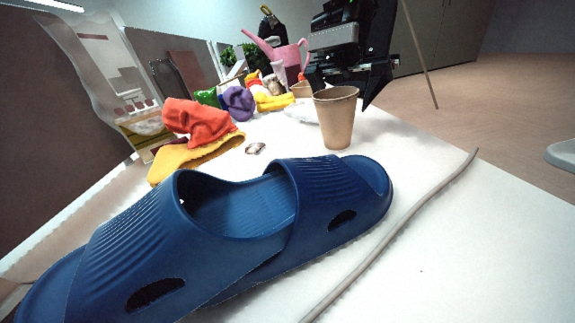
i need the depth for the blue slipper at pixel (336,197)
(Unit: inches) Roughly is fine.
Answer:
About 7 inches.
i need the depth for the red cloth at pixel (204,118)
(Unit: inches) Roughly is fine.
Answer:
About 17 inches.
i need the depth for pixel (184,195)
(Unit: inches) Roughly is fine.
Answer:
About 8 inches.
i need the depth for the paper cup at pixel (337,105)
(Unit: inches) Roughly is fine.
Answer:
About 11 inches.
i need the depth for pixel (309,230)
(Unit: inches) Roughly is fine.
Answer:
About 6 inches.
